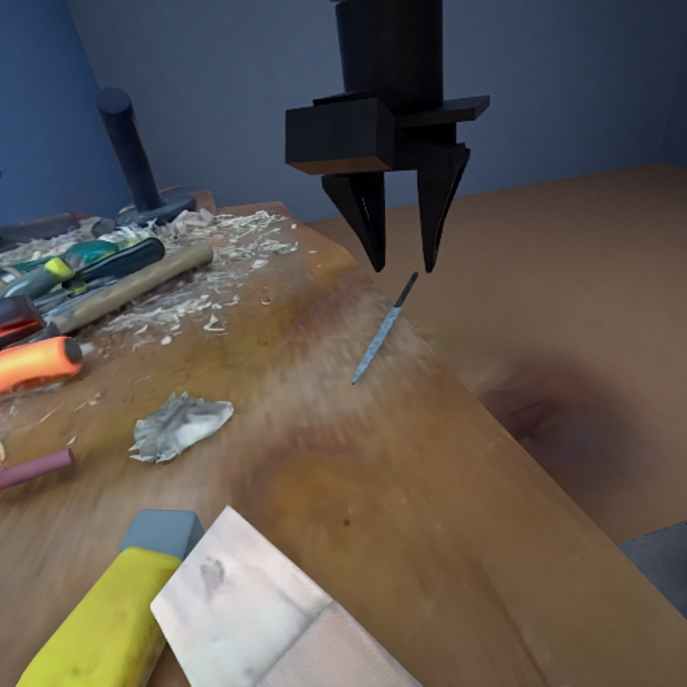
the small blue-grey hand file at (380, 334) depth value = 10.6 in.
viewer distance to pixel (330, 663) = 3.7 in.
pixel (408, 86) camera range = 8.9 in.
closer: the dark navy stand at (114, 114) or the orange handled chisel at (42, 366) = The orange handled chisel.
range the small blue-grey hand file at (380, 334) to the orange handled chisel at (42, 366) = 8.3 in.
pixel (197, 260) depth value = 16.0 in.
pixel (448, 173) distance to camera = 9.3 in.
z offset pixel (69, 354) from pixel (125, 658) = 6.0 in.
